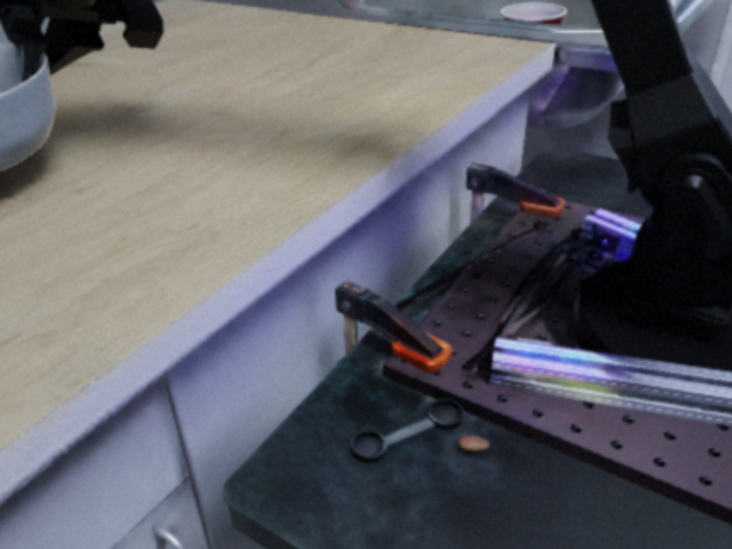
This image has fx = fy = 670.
Estimate the camera's range to pixel (590, 402). (Unit: inches) Round it.
19 inches.
Which is farther out, pixel (77, 43) or pixel (341, 539)?
Pixel (77, 43).
Depth of pixel (77, 48) from the viewer in inches? Round it.
22 inches.
How far away does pixel (365, 137) sit from the point where this was shot in inches? Round it.
24 inches.
What depth would a depth sensor at the camera report for pixel (24, 298) in inches? Round it.
17 inches.
If I'm looking through this camera, how far away is pixel (635, 106) in inches? Round it.
17 inches.
